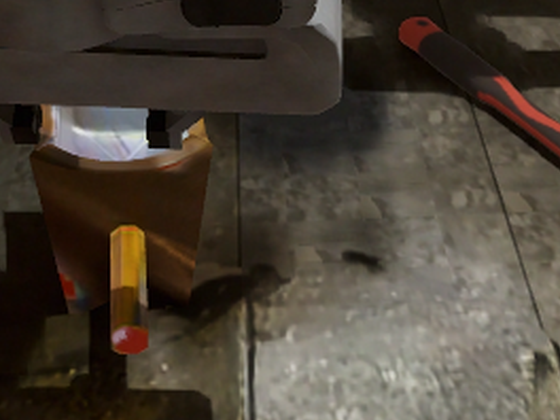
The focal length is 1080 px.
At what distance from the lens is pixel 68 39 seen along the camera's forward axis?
1.096 ft

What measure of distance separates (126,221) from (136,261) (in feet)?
0.094

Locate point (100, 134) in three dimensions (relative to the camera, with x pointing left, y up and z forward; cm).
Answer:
(10.0, 4.2, 60.6)

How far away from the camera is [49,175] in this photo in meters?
0.543

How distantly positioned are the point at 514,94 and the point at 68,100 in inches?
18.11

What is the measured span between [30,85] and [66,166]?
141mm

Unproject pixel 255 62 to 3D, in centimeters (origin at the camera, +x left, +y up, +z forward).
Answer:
(0.9, 5.3, 38.8)

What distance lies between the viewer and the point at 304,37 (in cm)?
36.1

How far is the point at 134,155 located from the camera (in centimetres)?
60.3

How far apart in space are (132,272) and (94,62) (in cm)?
17.9

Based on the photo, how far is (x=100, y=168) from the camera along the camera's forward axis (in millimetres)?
548

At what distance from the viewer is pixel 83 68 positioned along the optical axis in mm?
393

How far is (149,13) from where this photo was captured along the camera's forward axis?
0.332m

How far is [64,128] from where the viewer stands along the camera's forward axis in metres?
0.596

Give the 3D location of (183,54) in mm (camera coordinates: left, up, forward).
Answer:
(34, 55, 386)

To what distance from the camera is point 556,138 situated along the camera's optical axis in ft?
2.472
